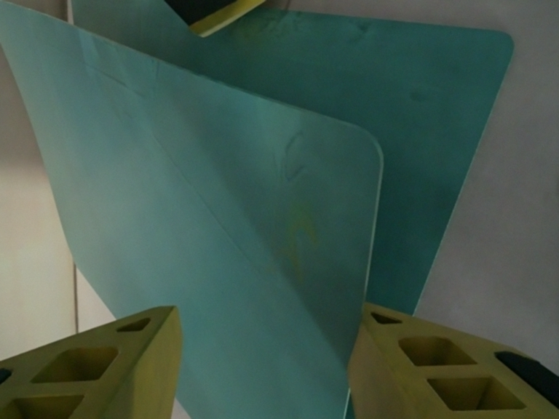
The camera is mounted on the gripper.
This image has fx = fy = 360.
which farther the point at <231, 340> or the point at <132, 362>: The point at <231, 340>
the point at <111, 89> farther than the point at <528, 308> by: 1 in
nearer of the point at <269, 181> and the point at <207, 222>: The point at <269, 181>
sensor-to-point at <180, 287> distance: 6 in
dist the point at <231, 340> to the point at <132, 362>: 3 in
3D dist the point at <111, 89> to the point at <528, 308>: 6 in
